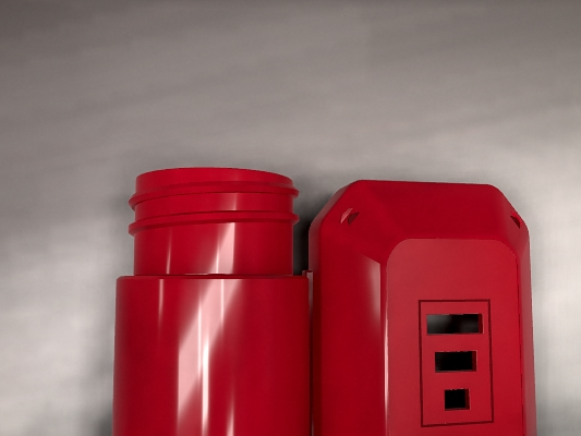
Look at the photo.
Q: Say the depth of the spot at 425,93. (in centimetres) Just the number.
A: 12.7
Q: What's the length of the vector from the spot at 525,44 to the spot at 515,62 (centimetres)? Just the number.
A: 0.5
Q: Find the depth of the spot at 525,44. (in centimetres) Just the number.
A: 12.7
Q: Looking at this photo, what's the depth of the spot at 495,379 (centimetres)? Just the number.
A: 10.0
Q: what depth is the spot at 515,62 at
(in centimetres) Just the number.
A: 12.7
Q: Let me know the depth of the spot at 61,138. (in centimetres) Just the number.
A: 12.9
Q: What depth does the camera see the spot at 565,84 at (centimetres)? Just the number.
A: 12.6
